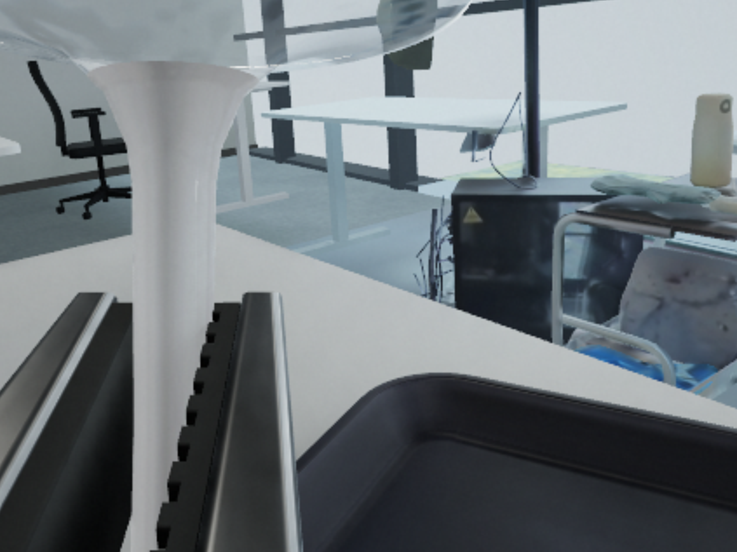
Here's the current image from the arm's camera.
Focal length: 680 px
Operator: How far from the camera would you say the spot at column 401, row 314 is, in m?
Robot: Approximately 0.555 m.
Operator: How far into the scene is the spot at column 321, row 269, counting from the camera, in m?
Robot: 0.671 m.
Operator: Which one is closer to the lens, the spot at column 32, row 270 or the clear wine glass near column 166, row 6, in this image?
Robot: That's the clear wine glass near column 166, row 6.
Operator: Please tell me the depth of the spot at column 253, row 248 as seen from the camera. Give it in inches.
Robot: Around 29.6 in.
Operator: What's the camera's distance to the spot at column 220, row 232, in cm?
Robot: That's 82.2 cm.
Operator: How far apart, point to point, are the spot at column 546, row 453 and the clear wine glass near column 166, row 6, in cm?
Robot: Estimated: 34.2 cm.
